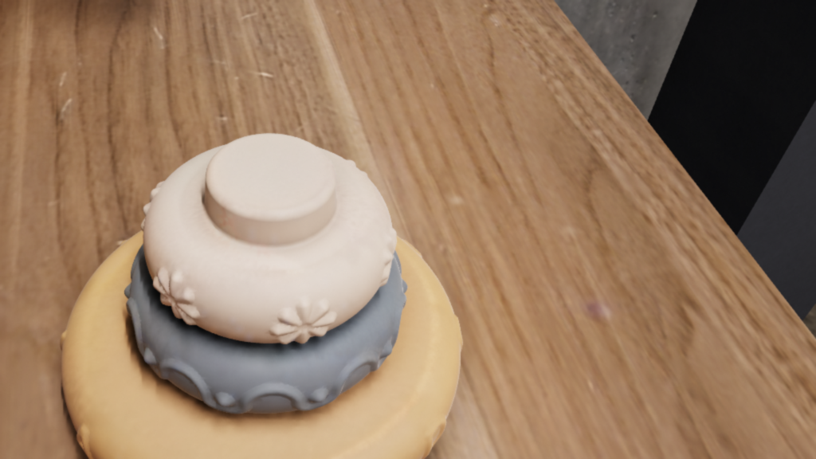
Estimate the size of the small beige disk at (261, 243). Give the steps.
Actual span ≈ 5.0 cm
Endpoints: (153, 286), (382, 197)
Span in the image = sqrt((382 - 153)^2 + (286 - 197)^2) = 246 px
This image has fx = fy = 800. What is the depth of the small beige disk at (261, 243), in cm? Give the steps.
Depth = focal length * actual span / span in the image = 800 * 5.0 / 246 = 16.3 cm
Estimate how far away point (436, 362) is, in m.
0.187
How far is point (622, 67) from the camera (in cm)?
123.8
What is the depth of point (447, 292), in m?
0.226
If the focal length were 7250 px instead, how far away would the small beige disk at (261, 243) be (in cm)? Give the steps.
Depth = focal length * actual span / span in the image = 7250 * 5.0 / 246 = 147.4 cm
